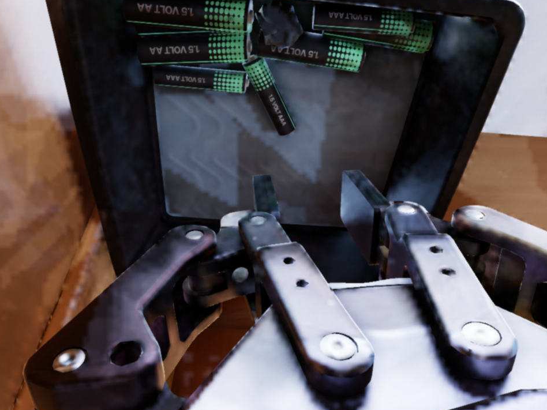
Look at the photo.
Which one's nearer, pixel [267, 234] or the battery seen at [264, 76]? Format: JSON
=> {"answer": "pixel [267, 234]"}
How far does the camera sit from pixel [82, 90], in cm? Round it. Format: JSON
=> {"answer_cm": 17}
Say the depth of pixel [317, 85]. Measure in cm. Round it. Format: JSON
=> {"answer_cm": 22}
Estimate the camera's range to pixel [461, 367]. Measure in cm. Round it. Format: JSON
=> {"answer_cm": 7}
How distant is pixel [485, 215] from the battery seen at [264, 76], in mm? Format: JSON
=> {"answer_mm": 124}
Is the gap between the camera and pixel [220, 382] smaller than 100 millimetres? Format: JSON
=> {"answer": true}
